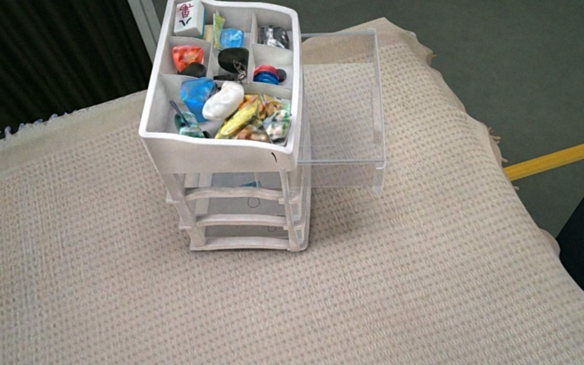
* **est. distance point (360,289) to the green yellow packet seen at (218,23):** 364 millimeters.
* **the white block seen at (195,13) depth value:** 646 millimeters.
* **est. distance point (195,141) to the white block seen at (195,13):** 176 millimeters.
* **farther of point (266,141) and the green yellow packet seen at (218,23):** The green yellow packet seen at (218,23).
* **point (416,211) z distance from camera:** 762 millimeters.
* **point (488,193) distance from viewpoint:** 768 millimeters.
